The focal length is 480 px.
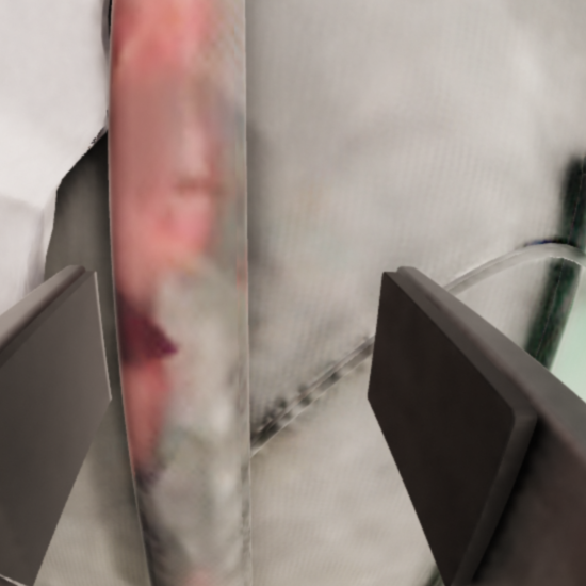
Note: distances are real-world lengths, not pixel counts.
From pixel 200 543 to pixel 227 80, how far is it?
0.114 meters

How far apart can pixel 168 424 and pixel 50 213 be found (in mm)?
56

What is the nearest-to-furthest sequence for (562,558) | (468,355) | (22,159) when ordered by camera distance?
(562,558), (468,355), (22,159)

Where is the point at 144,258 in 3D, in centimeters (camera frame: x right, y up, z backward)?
(-2.9, 0.7, -9.1)

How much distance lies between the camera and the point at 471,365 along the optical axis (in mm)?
53

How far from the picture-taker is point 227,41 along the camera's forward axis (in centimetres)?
8.1

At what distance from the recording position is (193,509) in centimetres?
11.2

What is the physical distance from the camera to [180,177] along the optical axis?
0.087 m

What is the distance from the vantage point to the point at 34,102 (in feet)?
0.243

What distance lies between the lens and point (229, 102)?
8.5 cm

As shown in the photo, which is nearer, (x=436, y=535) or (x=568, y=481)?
(x=568, y=481)

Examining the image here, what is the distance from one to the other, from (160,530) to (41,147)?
0.326 ft

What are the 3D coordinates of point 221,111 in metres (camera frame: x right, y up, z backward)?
(-0.013, 0.034, -0.084)

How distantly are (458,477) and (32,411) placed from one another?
0.182 feet

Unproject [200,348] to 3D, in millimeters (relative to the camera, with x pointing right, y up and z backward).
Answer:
(-19, -12, -98)

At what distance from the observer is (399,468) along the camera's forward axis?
0.076 meters

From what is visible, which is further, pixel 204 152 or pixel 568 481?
pixel 204 152

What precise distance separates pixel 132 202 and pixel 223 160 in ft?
0.063

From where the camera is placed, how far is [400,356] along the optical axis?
0.079 meters

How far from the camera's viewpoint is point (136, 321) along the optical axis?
0.312ft

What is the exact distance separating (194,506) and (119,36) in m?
0.110

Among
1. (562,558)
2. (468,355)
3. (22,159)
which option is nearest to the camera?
(562,558)
